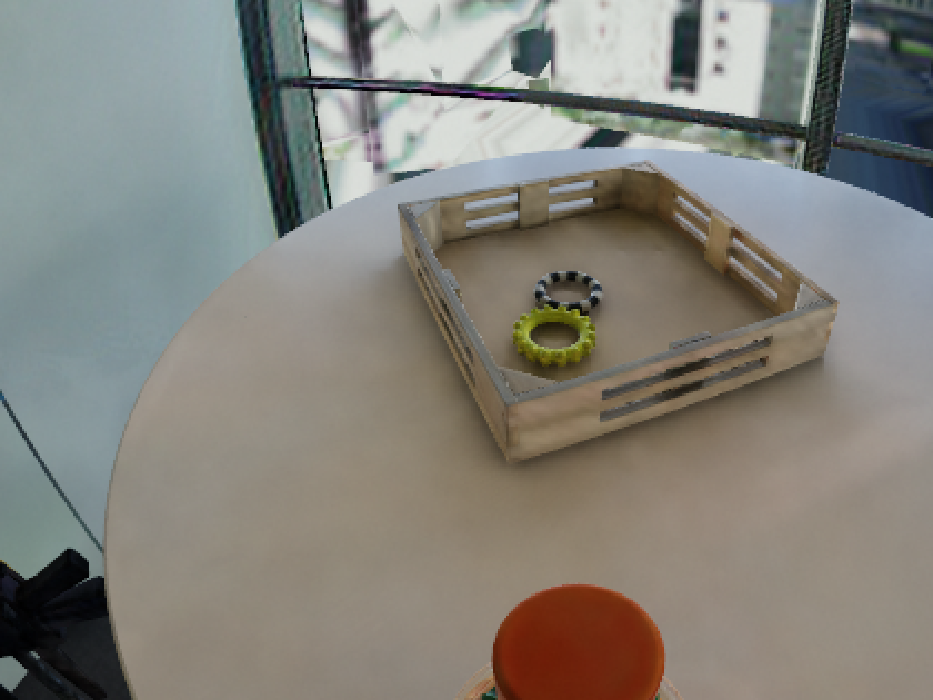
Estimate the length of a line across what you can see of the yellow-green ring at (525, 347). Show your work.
Actual size: about 6.4 cm
Edges: (513, 335), (594, 335)
Apparent size = 594 - 513 = 81 px
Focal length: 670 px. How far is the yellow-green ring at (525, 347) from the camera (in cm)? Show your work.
Depth = focal length * actual size / apparent size = 670 * 6.4 / 81 = 52.9 cm
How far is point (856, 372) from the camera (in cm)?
50.4
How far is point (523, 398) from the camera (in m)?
0.41
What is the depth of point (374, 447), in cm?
43.9
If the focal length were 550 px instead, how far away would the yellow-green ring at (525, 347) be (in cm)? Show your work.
Depth = focal length * actual size / apparent size = 550 * 6.4 / 81 = 43.5 cm
